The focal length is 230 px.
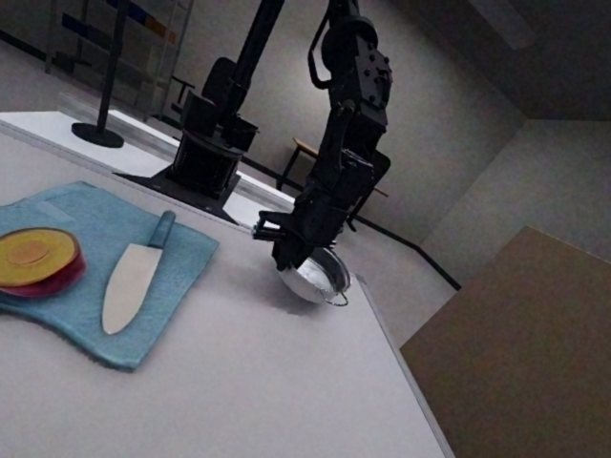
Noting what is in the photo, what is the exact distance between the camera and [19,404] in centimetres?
11.0

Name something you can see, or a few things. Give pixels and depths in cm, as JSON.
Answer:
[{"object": "silver pot", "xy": [326, 270], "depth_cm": 32.8}, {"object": "blue handled utensil", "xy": [122, 309], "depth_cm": 15.7}]

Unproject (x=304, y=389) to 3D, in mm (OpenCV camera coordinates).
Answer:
(-1, 133, 190)

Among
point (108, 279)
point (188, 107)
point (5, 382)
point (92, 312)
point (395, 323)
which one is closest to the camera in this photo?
point (5, 382)

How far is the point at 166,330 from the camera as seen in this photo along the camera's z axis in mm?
173

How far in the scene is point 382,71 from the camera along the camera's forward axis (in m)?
0.188

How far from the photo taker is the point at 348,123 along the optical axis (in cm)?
17.7

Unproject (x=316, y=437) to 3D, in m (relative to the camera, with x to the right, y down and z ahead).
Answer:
(0.008, 0.150, 0.164)

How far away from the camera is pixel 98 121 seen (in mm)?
428

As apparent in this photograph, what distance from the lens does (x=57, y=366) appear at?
12.7 cm

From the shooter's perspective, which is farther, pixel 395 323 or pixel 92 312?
pixel 395 323

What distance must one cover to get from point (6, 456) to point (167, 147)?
1.713 feet

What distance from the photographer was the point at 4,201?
0.634 ft

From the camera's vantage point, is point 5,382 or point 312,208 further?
point 312,208

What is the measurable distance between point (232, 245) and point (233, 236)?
0.025m

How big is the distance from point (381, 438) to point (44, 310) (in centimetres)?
25.7

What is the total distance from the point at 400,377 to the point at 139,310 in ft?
0.886

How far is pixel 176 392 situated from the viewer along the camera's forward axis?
0.475 feet
